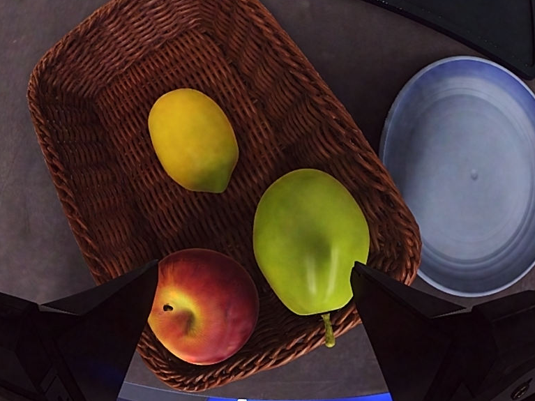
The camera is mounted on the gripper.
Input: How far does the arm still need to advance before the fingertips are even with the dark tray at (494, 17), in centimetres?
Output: Close to 13.9 centimeters.
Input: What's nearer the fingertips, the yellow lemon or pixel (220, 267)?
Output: It would be pixel (220, 267).
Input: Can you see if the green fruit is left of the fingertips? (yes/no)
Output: no
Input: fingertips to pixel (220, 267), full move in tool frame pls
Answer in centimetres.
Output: It's 2.1 centimeters to the left, 1.5 centimeters down and 3.3 centimeters forward.
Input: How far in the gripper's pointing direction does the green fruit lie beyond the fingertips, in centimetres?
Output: Looks like 1.7 centimeters.
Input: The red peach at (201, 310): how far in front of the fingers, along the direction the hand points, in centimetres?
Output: About 1.8 centimeters, forward only.
